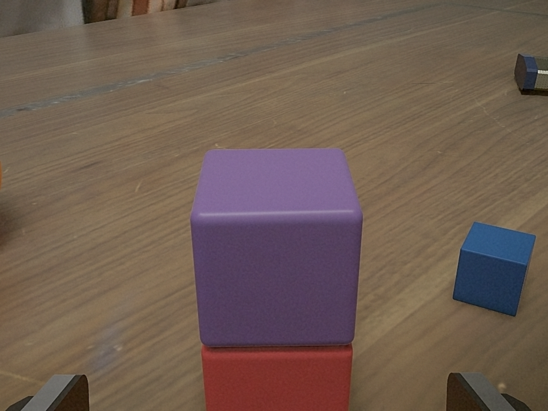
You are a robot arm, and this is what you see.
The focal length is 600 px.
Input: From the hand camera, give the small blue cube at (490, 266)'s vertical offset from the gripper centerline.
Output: up: 1.6 centimeters
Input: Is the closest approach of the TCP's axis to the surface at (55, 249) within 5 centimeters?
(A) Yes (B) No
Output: B
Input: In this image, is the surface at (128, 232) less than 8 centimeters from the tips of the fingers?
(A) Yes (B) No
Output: B
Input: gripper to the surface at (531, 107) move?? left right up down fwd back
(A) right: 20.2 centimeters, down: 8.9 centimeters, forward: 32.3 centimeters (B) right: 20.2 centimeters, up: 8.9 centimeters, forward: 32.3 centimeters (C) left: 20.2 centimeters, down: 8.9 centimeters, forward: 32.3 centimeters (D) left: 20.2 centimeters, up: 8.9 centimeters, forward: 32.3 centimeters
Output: B
